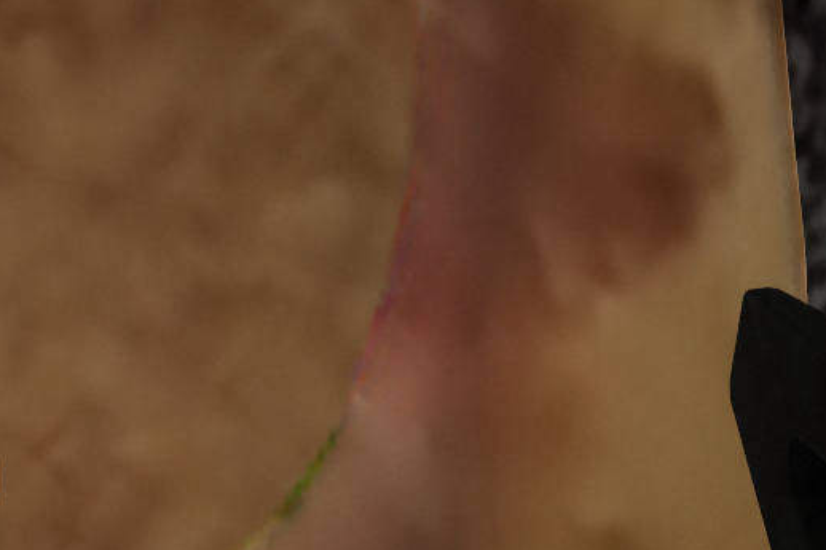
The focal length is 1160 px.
Q: In the direction the fingers point, how far is point (x=51, y=362) ahead of the jaws, in inches? Reply in plain English.
A: Estimated 4.0 in.
Q: Relative to my fingertips, how far to the side is point (x=51, y=362), in inches? Reply in plain English.
A: It comes to 2.3 in to the left.
